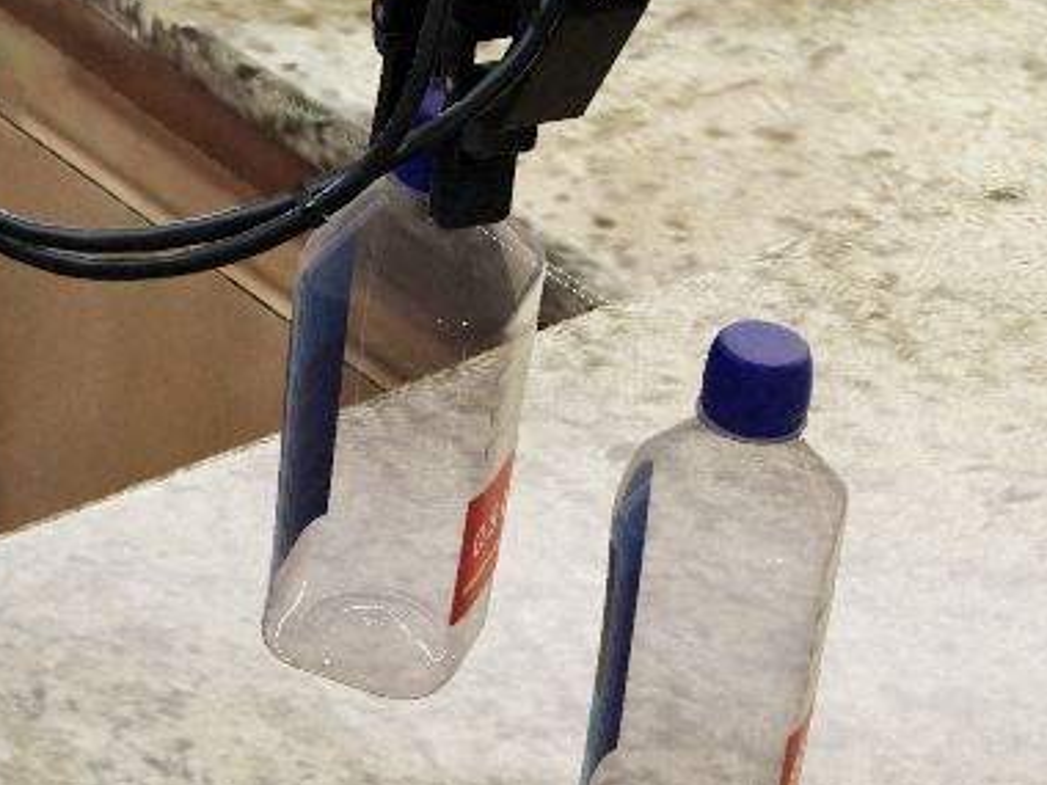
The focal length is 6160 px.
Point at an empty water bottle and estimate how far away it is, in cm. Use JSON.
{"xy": [698, 662], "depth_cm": 171.3}
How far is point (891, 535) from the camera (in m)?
1.953
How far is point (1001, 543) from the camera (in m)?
1.955
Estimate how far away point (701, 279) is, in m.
2.074
